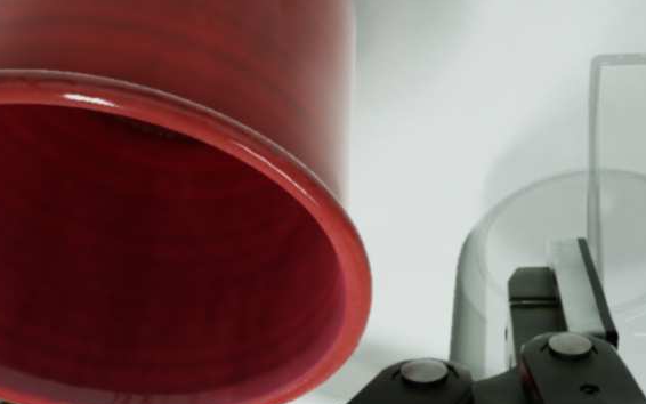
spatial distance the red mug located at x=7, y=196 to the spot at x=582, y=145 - 13.6 cm.
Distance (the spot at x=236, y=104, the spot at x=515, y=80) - 10.1 cm.
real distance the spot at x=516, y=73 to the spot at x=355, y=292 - 9.0 cm.
